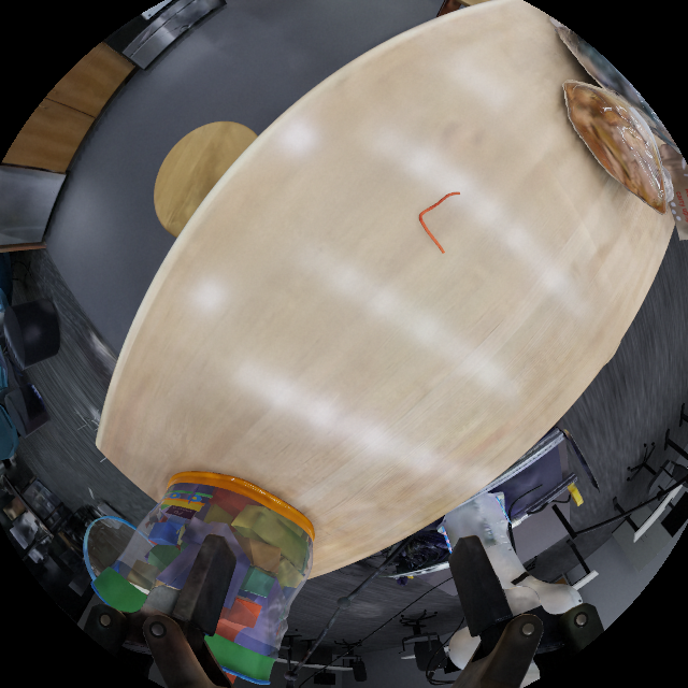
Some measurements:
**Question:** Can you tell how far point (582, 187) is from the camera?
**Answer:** Around 22.3 cm.

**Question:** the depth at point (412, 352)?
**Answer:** Around 29.7 cm.

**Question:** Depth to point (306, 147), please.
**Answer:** Around 23.0 cm.

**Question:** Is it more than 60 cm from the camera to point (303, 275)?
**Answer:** No.

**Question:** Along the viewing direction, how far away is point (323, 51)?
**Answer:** Around 82.9 cm.

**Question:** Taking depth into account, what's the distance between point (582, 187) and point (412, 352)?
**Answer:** Around 35.5 cm.

